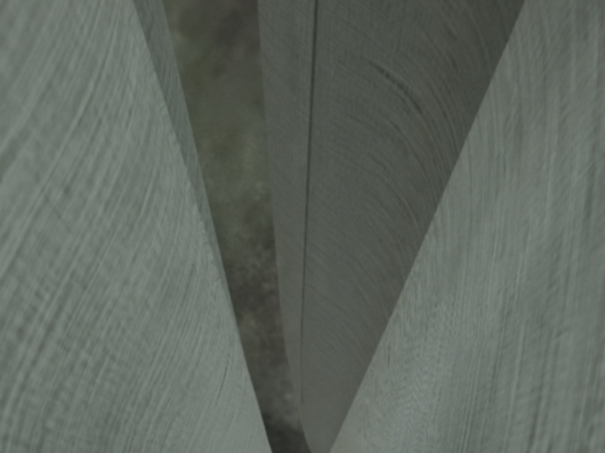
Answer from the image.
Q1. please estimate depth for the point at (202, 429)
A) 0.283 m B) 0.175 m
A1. B

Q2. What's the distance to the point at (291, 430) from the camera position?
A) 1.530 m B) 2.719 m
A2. A

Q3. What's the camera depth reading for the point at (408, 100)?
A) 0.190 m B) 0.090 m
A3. A

